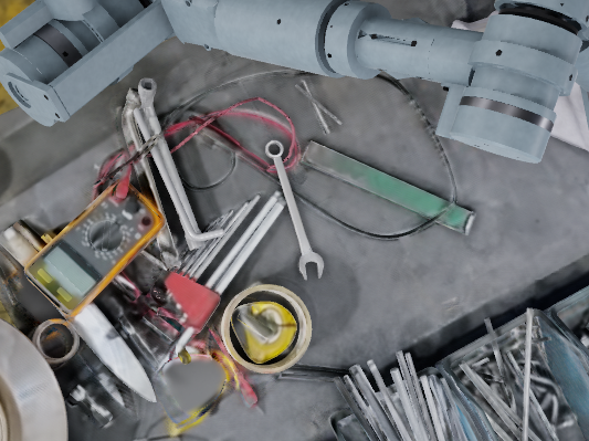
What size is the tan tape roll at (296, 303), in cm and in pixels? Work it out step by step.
Actual size: about 9.1 cm
Edges: (235, 296), (298, 360)
Size in the image = sqrt((298 - 235)^2 + (360 - 296)^2) = 90 px
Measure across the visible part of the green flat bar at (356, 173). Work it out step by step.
Actual size: about 16.5 cm
Edges: (306, 151), (441, 211)
Size in the image = sqrt((441 - 306)^2 + (211 - 151)^2) = 148 px
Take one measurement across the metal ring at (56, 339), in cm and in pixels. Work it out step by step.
Actual size: about 4.6 cm
Edges: (43, 322), (70, 357)
Size in the image = sqrt((70 - 43)^2 + (357 - 322)^2) = 44 px
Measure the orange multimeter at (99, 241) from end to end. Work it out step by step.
Actual size: about 14.2 cm
Edges: (45, 296), (144, 197)
Size in the image = sqrt((144 - 45)^2 + (296 - 197)^2) = 140 px
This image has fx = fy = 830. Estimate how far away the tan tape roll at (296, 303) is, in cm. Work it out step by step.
Distance = focal length * actual size / size in the image = 830 * 9.1 / 90 = 83.9 cm
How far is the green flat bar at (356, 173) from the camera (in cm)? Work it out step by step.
Distance = focal length * actual size / size in the image = 830 * 16.5 / 148 = 92.5 cm
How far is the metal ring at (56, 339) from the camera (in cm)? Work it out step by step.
Distance = focal length * actual size / size in the image = 830 * 4.6 / 44 = 86.8 cm
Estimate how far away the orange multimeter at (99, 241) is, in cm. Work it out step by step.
Distance = focal length * actual size / size in the image = 830 * 14.2 / 140 = 84.2 cm
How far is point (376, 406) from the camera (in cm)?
83.6
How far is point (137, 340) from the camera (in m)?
0.868
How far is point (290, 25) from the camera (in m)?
0.530
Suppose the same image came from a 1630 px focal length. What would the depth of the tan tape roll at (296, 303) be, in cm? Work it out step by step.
Distance = focal length * actual size / size in the image = 1630 * 9.1 / 90 = 164.8 cm
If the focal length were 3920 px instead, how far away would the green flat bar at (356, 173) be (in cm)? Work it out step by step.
Distance = focal length * actual size / size in the image = 3920 * 16.5 / 148 = 437.0 cm
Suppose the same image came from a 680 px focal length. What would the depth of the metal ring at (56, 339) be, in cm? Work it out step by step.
Distance = focal length * actual size / size in the image = 680 * 4.6 / 44 = 71.1 cm
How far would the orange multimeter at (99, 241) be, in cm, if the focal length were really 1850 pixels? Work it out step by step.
Distance = focal length * actual size / size in the image = 1850 * 14.2 / 140 = 187.6 cm
